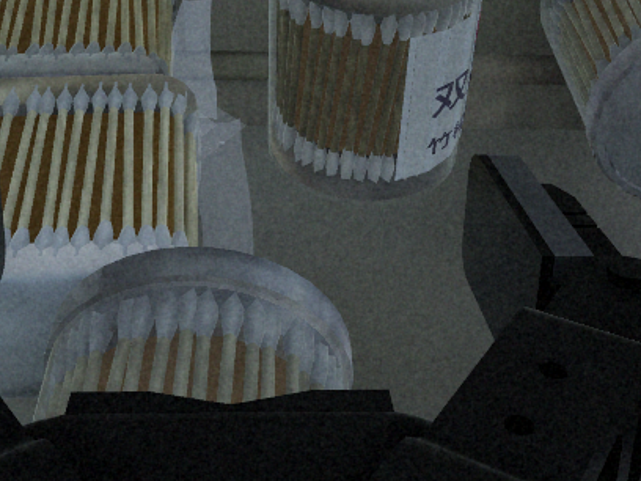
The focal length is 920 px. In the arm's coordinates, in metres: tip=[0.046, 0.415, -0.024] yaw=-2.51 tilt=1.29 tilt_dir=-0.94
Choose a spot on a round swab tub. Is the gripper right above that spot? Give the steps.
Round swab tub: pixel (382, 96)
Spot straight below the gripper: (237, 267)
Offset right in the picture: about 0.037 m
Offset up in the picture: about 0.078 m
Picture right, in the arm's axes = (cos(yaw), sin(yaw)) = (cos(-2.51), sin(-2.51)) = (-0.807, -0.590)
Picture up, in the arm's axes = (-sin(yaw), cos(yaw)) = (0.590, -0.807)
Move = offset right * picture right + offset up * picture up = 0.037 * (-0.807, -0.590) + 0.078 * (0.590, -0.807) = (0.016, -0.085) m
New position = tip + move = (0.046, 0.415) + (0.016, -0.085) = (0.062, 0.330) m
Length of the move = sqrt(0.016^2 + (-0.085)^2) = 0.086 m
Lined up (within 0.02 m)? 0.086 >= 0.02, so no
